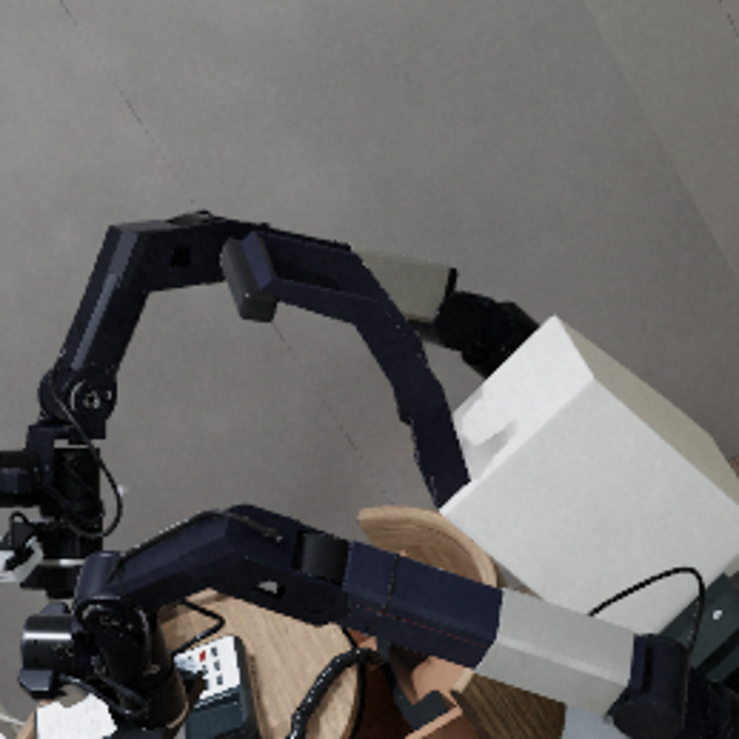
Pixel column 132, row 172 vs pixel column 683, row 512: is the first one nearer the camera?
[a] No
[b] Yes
a
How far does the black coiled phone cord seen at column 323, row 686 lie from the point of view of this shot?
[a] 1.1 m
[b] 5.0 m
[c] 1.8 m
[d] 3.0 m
d
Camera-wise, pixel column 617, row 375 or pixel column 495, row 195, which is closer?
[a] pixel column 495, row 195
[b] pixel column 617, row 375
b
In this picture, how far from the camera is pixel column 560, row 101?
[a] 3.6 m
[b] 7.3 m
a
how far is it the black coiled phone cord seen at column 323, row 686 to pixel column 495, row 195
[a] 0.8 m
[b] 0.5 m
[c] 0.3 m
a
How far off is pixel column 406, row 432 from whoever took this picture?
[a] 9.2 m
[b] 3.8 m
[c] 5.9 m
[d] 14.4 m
b
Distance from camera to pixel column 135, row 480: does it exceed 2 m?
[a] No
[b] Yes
b
